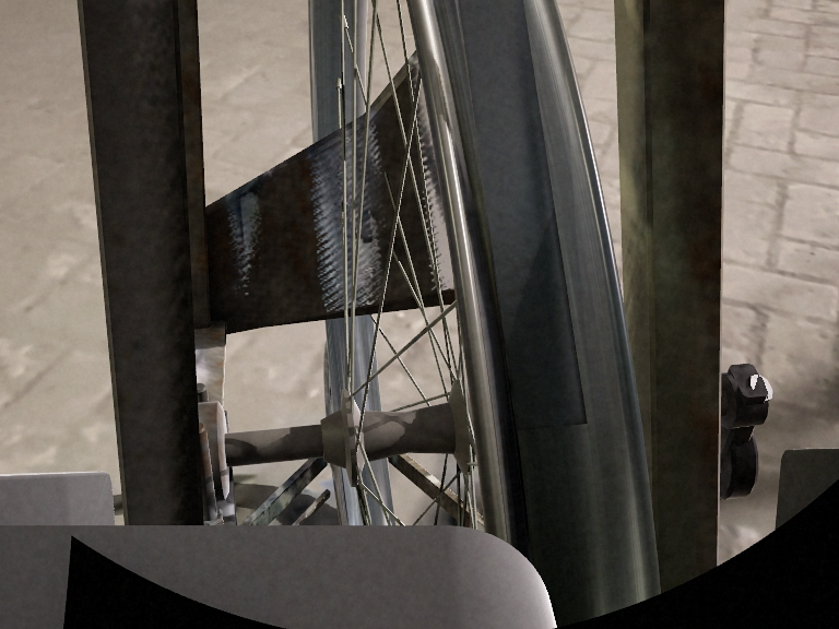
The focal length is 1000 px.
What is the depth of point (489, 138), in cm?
25.0
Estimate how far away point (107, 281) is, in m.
0.30
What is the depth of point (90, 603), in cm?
1.7
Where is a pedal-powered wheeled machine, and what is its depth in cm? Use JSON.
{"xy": [434, 218], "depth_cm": 64.9}
